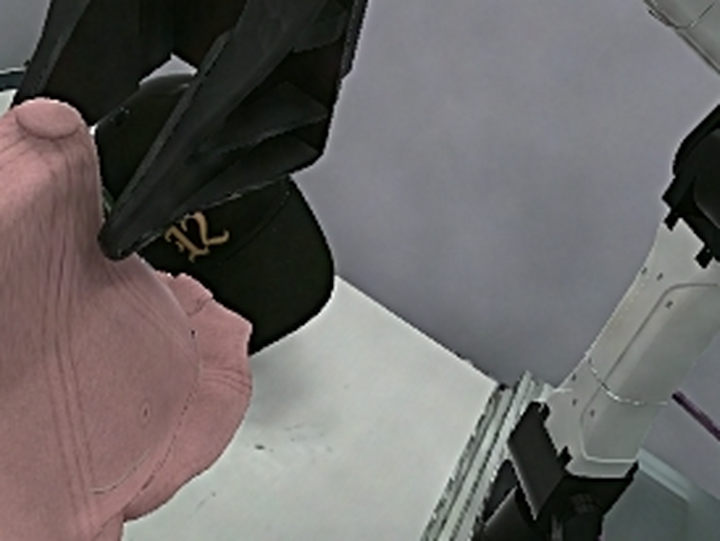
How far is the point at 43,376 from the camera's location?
0.742 feet

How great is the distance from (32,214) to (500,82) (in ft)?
2.197

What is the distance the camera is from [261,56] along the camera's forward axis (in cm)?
20.5

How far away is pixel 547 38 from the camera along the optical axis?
0.748m

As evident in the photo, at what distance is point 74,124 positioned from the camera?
0.200 metres

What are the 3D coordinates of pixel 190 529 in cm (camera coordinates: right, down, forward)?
(-11.7, 18.0, 58.0)

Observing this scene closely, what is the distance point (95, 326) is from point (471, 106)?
0.639 m

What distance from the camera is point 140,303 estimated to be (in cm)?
26.0

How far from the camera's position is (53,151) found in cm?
19.7

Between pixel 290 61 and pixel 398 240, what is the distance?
683mm

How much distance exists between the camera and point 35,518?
22.4 cm

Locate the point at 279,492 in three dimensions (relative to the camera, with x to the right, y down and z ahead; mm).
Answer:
(-59, 172, 633)

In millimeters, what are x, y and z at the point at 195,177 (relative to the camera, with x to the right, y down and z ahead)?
(-49, -30, 234)

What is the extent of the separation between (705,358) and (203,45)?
0.726 metres

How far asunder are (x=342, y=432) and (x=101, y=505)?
18.74 inches

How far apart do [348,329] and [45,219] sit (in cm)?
63.8

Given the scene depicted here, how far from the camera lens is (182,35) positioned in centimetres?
26.8

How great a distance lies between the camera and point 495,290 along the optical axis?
2.918ft
